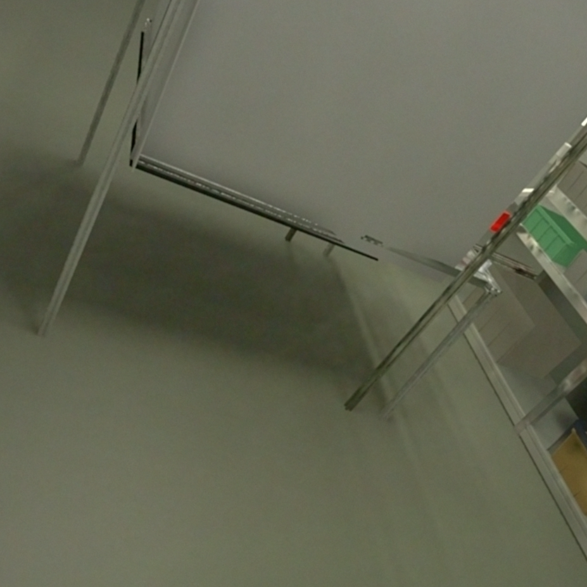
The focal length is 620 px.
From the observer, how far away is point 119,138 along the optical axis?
5.471 feet

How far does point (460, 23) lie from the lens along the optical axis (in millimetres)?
1616

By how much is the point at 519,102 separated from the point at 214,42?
877 mm

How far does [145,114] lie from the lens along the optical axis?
71.56 inches

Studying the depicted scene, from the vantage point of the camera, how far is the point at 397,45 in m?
1.638

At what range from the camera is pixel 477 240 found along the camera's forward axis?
2.100 m

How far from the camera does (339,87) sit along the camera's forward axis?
1695mm

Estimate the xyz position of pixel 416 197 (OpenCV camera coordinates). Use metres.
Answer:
(0.390, -0.304, 1.954)

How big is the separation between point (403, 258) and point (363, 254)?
151 millimetres

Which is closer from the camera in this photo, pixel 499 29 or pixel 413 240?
pixel 499 29

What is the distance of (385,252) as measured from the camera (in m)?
2.086

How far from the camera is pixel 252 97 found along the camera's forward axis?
1.687m

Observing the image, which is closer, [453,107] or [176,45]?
[176,45]

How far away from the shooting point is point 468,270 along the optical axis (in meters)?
2.144

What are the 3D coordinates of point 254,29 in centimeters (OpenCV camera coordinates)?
(-9.9, -67.0, 157.5)

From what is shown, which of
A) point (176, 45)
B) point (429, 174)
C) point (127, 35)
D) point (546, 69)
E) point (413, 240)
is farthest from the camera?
point (127, 35)

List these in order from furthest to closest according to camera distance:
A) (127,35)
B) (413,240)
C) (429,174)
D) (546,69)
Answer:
(127,35) → (413,240) → (429,174) → (546,69)

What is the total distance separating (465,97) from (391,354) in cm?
103.2

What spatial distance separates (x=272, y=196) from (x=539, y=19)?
2.849 feet

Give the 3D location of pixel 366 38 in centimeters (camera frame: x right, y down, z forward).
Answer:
(19.0, -66.6, 161.8)

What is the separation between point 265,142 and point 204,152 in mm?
176

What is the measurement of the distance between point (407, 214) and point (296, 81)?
22.71 inches

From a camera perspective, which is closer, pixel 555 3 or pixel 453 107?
pixel 555 3
